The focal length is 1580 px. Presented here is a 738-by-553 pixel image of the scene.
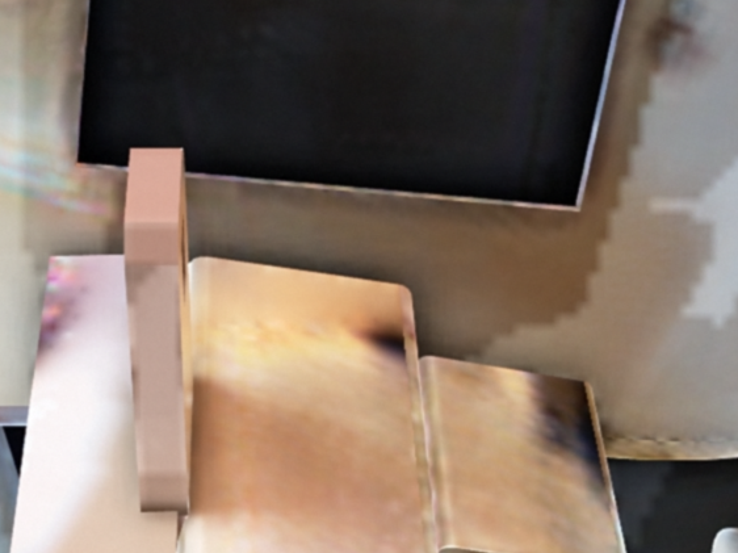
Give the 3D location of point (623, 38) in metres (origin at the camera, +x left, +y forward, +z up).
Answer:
(-0.023, 0.143, 0.021)

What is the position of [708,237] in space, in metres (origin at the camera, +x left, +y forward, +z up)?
(-0.031, 0.149, 0.004)

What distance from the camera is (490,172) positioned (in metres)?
0.159

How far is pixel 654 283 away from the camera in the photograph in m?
0.150

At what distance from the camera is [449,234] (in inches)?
5.78

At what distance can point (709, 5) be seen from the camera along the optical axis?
0.143 meters

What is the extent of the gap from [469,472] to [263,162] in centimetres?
4.5

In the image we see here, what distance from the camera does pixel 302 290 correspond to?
136mm

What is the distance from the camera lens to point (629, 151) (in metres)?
0.146

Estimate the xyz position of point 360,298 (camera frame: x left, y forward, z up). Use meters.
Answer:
(0.001, 0.137, -0.002)

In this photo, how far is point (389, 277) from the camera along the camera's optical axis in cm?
14.8

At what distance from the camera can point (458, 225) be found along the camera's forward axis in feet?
0.481

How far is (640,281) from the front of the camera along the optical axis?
15.0cm

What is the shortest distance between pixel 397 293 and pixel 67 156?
32 millimetres
